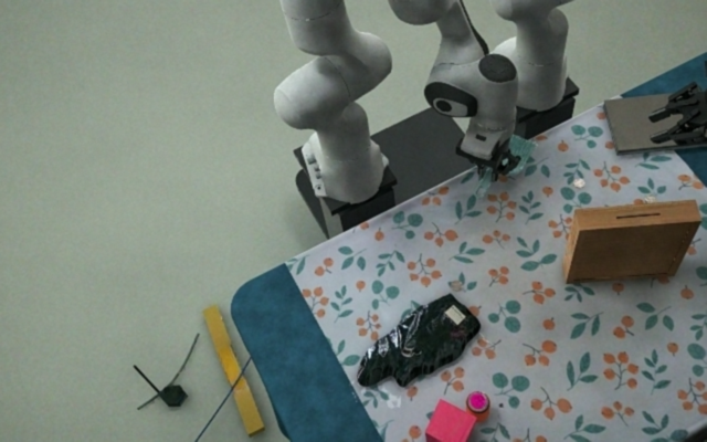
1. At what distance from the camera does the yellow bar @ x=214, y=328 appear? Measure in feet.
8 feet
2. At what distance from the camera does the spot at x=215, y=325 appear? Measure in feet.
8 feet
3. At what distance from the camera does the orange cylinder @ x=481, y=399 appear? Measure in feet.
5 feet
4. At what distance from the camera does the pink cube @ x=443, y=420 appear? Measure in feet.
5 feet
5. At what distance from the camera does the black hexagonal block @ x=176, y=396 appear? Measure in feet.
8 feet
